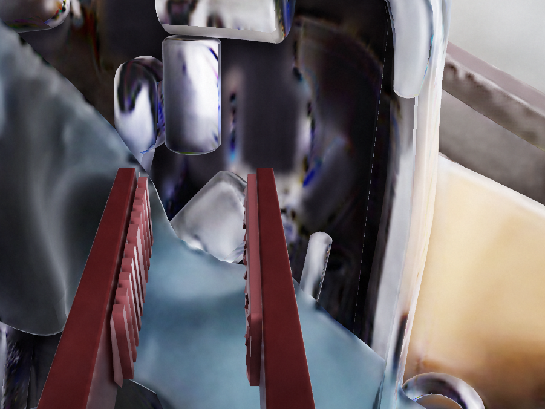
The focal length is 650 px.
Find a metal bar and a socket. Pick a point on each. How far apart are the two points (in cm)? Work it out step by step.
Metal bar: pixel (314, 246), depth ≈ 18.8 cm
Socket: pixel (197, 103), depth ≈ 19.5 cm
Difference across the image ≈ 5.4 cm
Depth difference = 19.5 - 18.8 = 0.7 cm
Straight-line distance = sqrt(difference across the image^2 + depth difference^2) = sqrt(5.4^2 + 0.7^2) = 5.4 cm
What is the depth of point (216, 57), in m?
0.194
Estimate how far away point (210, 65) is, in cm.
19.3
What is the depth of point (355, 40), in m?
0.188
